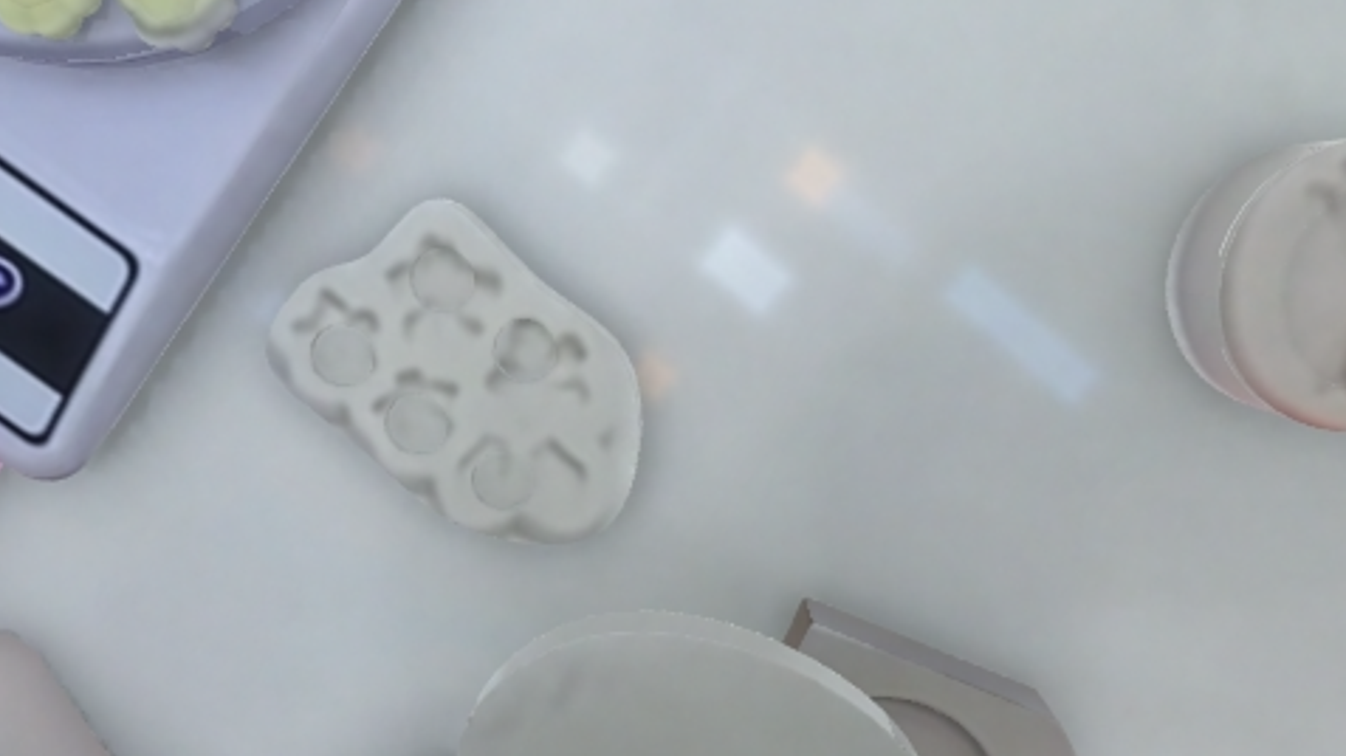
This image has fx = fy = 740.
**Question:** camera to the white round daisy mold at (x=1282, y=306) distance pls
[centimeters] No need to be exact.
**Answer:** 16 centimeters.

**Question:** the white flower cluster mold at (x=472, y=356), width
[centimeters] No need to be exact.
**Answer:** 6 centimeters.

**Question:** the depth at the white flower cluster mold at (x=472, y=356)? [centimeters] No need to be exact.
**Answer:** 17 centimeters.

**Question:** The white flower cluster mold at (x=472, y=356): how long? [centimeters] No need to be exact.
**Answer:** 9 centimeters.

